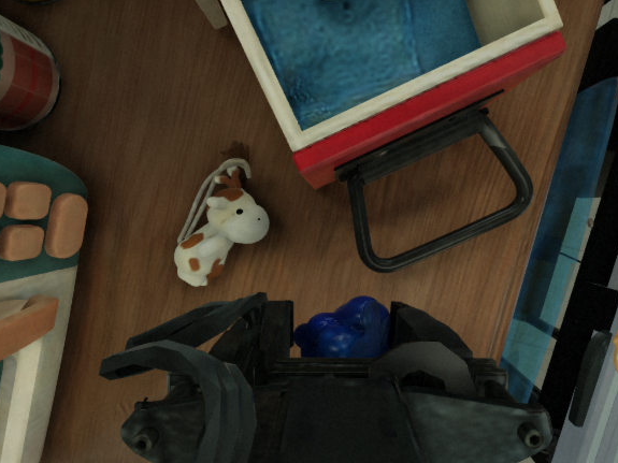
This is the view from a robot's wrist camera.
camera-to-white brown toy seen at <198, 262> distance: 18.8 cm
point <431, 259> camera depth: 19.8 cm
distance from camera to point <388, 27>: 14.1 cm
